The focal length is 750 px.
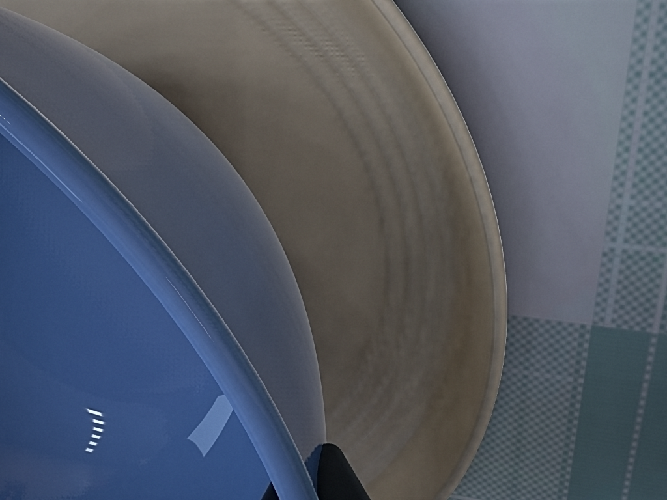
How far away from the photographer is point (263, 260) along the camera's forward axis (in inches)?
4.10

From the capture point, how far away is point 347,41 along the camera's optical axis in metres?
0.15

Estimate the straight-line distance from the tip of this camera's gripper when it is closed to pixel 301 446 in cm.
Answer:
2.7

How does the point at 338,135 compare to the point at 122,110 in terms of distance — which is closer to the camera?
the point at 122,110

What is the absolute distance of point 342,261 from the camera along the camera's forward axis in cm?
17.4

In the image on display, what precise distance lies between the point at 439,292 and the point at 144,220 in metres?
0.11

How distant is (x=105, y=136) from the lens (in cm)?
8.3

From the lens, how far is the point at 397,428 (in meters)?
0.19

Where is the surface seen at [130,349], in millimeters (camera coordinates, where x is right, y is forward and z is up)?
(-50, 183, -24)

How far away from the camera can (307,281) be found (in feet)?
0.59

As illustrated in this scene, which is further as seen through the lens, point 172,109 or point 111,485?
point 111,485

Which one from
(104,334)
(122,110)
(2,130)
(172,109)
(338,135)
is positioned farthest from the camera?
(104,334)

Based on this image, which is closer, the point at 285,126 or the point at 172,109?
the point at 172,109

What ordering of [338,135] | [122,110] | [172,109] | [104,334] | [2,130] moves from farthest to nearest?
[104,334] > [338,135] > [172,109] > [122,110] > [2,130]

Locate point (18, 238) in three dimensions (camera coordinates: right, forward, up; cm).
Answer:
(-7.5, 17.7, 0.3)

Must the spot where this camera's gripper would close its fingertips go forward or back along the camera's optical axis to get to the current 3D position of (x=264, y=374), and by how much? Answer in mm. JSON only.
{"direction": "back", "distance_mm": 30}

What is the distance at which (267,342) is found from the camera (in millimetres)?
90

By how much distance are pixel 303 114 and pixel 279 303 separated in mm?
69

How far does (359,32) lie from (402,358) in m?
0.08

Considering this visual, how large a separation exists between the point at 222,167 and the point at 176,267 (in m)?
0.05

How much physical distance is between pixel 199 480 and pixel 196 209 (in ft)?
0.34

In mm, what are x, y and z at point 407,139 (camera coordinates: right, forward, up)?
(15, 153, 23)

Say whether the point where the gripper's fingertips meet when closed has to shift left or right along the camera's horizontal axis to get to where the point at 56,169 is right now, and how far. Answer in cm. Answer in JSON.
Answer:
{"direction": "left", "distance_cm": 2.1}

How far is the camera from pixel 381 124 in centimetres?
15.5

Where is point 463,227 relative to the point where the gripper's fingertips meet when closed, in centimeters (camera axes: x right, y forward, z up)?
(3.0, 4.0, 4.0)

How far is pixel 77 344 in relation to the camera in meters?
0.19

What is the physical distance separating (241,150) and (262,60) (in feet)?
0.07
